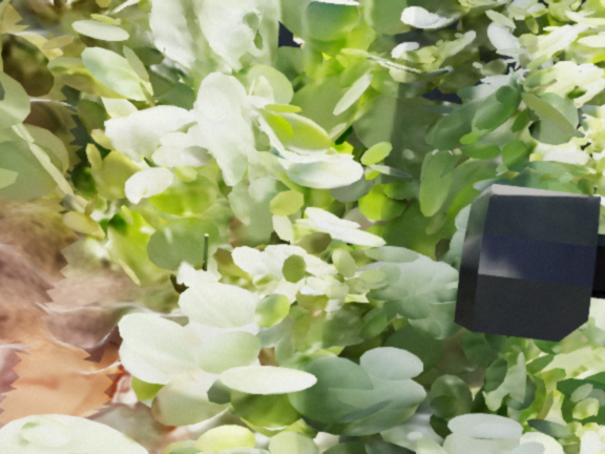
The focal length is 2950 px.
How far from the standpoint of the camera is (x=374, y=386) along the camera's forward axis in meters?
0.950

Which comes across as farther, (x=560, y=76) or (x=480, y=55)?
(x=480, y=55)

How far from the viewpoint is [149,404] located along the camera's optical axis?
1.027 meters

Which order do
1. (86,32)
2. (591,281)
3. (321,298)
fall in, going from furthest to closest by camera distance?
(86,32), (321,298), (591,281)

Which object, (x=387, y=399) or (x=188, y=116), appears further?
(x=188, y=116)

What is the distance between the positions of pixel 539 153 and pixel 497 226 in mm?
213

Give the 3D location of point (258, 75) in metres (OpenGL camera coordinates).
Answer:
(-0.016, 0.055, -1.070)

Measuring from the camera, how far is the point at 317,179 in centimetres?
105.3

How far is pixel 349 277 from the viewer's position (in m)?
0.977

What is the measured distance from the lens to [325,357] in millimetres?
957

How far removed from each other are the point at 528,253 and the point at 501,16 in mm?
226

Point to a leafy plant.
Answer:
(251, 106)

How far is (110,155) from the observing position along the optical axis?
114.1 centimetres

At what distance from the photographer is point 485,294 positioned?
0.856 meters

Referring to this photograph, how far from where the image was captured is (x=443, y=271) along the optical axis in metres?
1.002

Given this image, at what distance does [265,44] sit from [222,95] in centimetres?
10.7

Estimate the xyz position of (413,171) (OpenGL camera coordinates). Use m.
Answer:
(0.041, 0.020, -1.086)

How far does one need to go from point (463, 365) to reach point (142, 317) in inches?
5.67
